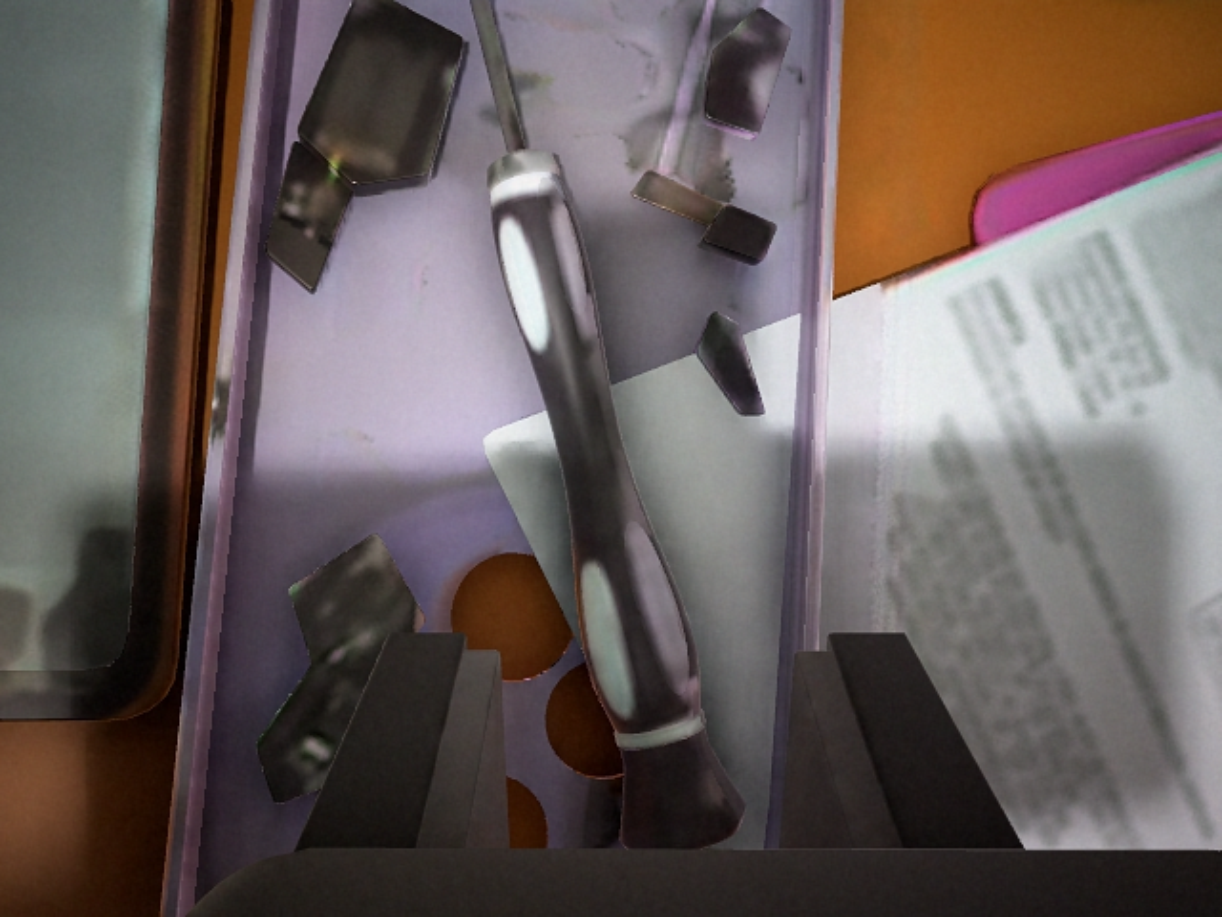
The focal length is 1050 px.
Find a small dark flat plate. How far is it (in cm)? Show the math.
Position in the image: (749, 71)
Endpoints: (723, 130), (761, 7)
Apparent span = √((761 - 723)² + (130 - 7)²) = 129 px
True span ≈ 2.1 cm
Depth = focal length × true span / apparent span = 1050 × 2.1 / 129 = 17.1 cm
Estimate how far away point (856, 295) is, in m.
0.166
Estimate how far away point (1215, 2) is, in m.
0.192
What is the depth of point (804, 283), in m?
0.163
